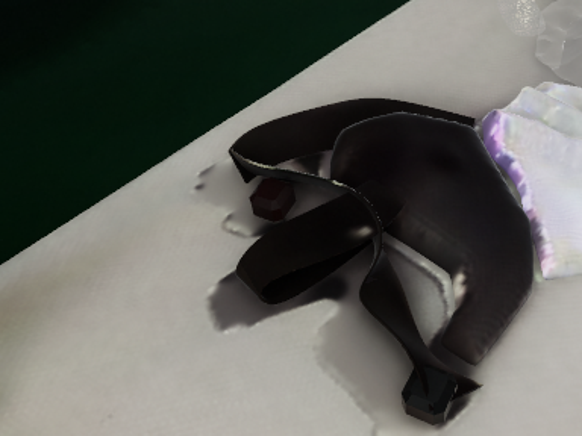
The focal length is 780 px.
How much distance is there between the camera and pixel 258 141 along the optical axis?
491 mm

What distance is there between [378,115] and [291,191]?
8.3cm

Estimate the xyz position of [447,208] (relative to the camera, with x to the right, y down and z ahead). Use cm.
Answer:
(8.9, -0.6, 43.7)

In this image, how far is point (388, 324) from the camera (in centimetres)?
38.4

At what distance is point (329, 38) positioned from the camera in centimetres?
61.5

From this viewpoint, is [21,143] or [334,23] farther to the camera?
[334,23]

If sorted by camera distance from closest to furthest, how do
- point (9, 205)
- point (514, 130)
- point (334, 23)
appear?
point (514, 130) → point (9, 205) → point (334, 23)

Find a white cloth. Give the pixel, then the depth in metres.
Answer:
[569,205], 0.436 metres

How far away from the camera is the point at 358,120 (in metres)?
0.499

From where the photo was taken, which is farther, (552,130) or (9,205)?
(9,205)

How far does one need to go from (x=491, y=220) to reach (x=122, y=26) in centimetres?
38.1

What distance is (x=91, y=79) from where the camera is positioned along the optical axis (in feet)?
2.028

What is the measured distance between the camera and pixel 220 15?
654 mm

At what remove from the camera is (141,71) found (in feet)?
2.023

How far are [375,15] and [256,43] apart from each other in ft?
0.323

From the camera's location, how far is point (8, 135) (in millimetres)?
586

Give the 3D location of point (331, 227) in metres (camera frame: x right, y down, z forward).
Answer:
(0.022, 0.005, 0.423)

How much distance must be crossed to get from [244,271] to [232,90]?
20.9cm
